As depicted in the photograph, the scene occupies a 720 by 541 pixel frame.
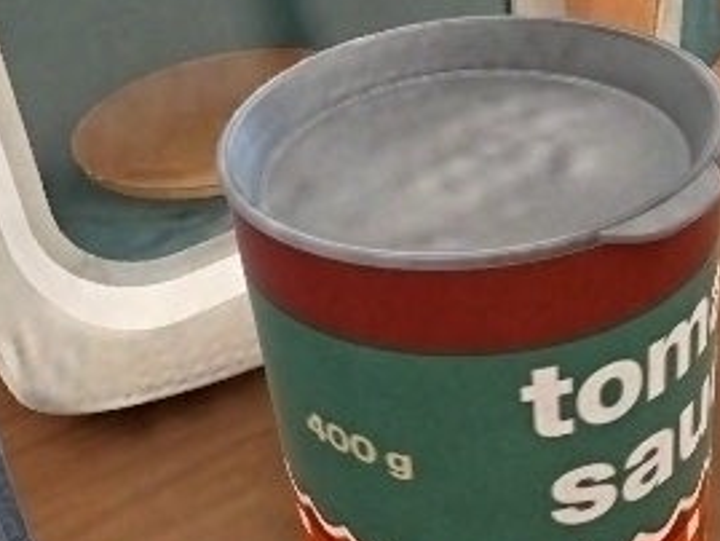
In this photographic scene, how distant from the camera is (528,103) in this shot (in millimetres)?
158

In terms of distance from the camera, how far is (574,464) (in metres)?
0.135

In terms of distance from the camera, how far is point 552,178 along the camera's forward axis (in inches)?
5.55

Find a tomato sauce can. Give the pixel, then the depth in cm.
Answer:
(421, 285), 12.0 cm

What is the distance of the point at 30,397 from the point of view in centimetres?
19.8

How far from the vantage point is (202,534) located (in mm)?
197

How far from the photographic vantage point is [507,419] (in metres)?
0.130

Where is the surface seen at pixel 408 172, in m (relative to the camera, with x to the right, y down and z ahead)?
(0.006, -0.013, 0.147)

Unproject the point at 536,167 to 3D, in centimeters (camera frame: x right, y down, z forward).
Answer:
(2.3, -1.4, 14.4)

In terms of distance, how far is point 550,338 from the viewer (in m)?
0.124

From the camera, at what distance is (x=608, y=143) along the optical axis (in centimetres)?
14.6
